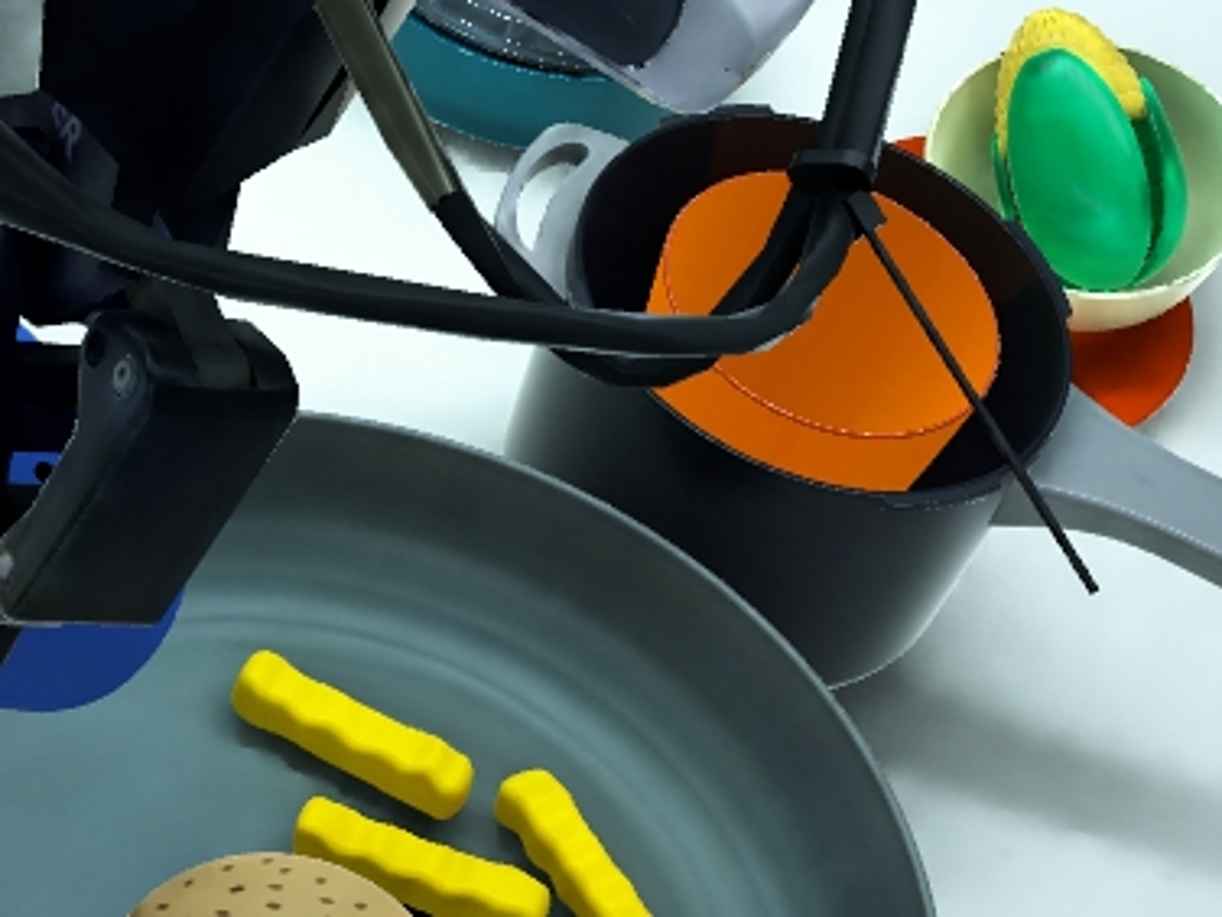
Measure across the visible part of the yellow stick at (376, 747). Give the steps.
True size ≈ 5.3 cm
Opposite edges: (237, 676), (467, 793)
Apparent size = sqrt((467 - 237)^2 + (793 - 676)^2) = 258 px
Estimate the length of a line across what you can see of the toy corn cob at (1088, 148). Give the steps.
True size ≈ 4.4 cm
Opposite edges: (994, 167), (1173, 132)
Apparent size = sqrt((1173 - 994)^2 + (167 - 132)^2) = 182 px
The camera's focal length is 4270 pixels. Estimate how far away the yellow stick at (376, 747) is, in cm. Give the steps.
Distance from the camera = focal length * true size / apparent size = 4270 * 5.3 / 258 = 87.7 cm
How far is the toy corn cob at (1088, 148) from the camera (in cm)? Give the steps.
Distance from the camera = focal length * true size / apparent size = 4270 * 4.4 / 182 = 103.2 cm
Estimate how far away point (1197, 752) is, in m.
0.98
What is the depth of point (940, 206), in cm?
97.5
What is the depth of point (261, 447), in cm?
65.0
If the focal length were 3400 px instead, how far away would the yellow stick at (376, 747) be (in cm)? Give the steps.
Distance from the camera = focal length * true size / apparent size = 3400 * 5.3 / 258 = 69.8 cm
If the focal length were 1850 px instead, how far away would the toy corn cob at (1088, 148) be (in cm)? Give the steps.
Distance from the camera = focal length * true size / apparent size = 1850 * 4.4 / 182 = 44.7 cm
